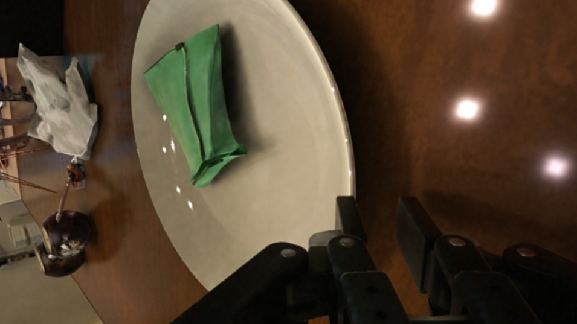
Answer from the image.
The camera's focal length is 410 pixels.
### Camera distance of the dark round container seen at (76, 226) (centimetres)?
54.6

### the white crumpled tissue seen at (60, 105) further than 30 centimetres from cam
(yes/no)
yes

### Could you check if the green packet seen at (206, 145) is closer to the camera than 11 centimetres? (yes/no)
no

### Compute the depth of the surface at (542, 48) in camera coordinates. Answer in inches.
5.5

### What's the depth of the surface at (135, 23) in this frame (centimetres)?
35.1

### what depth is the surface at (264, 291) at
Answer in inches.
4.1

